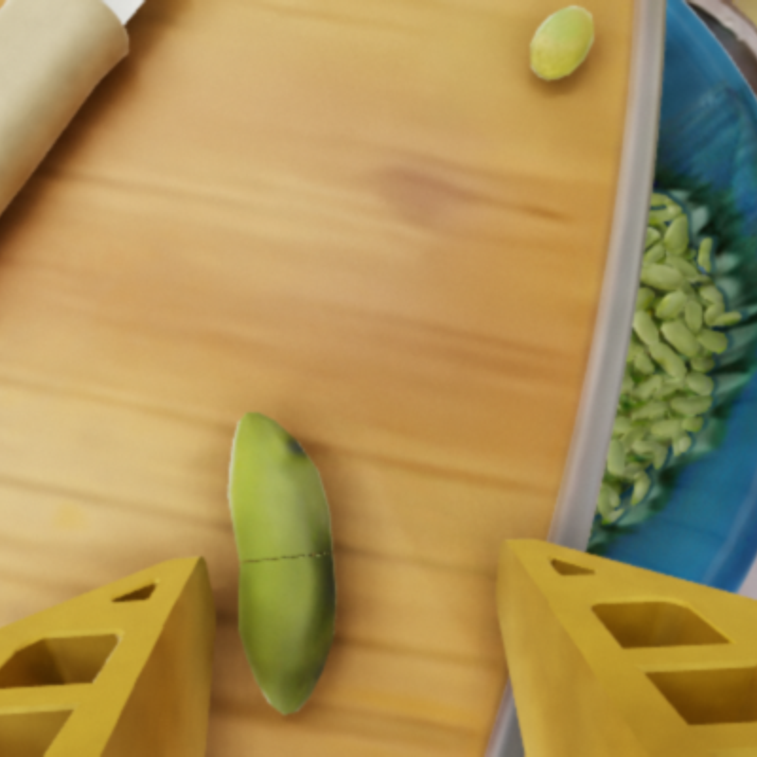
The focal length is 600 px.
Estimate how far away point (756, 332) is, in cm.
25.5
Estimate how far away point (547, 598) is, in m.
0.068
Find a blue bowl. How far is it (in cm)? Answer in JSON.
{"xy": [729, 146], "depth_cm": 26.8}
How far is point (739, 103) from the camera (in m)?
0.264
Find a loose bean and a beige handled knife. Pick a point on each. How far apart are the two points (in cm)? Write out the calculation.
Loose bean: pixel (557, 59), depth ≈ 11.0 cm
Beige handled knife: pixel (40, 52), depth ≈ 9.9 cm
Difference across the image ≈ 9.0 cm
Depth difference = 11.0 - 9.9 = 1.1 cm
Straight-line distance = sqrt(difference across the image^2 + depth difference^2) = sqrt(9.0^2 + 1.1^2) = 9.1 cm
